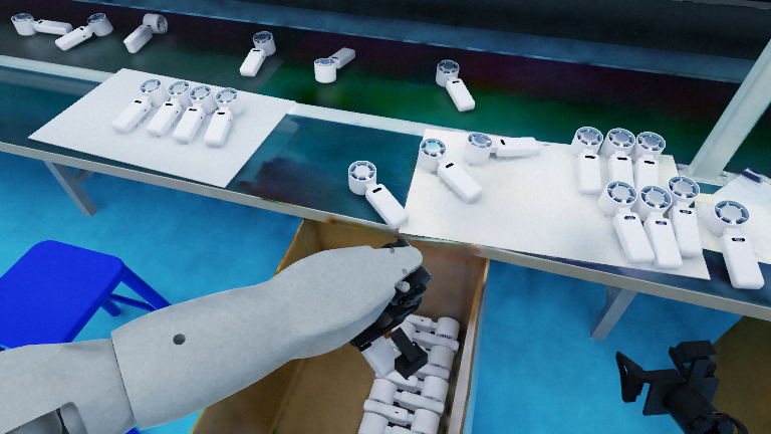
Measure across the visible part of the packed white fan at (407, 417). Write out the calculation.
Actual size ≈ 16.9 cm
Opposite edges: (363, 406), (438, 425)
Size in the image = √((438 - 363)² + (425 - 406)²) = 77 px
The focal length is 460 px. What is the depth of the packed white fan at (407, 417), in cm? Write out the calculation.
Distance = focal length × actual size / size in the image = 460 × 16.9 / 77 = 101.0 cm
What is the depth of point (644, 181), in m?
0.921
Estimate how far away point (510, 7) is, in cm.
154.0
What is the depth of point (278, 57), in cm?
134.9
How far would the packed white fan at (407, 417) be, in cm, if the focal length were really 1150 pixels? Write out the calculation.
Distance = focal length × actual size / size in the image = 1150 × 16.9 / 77 = 252.4 cm
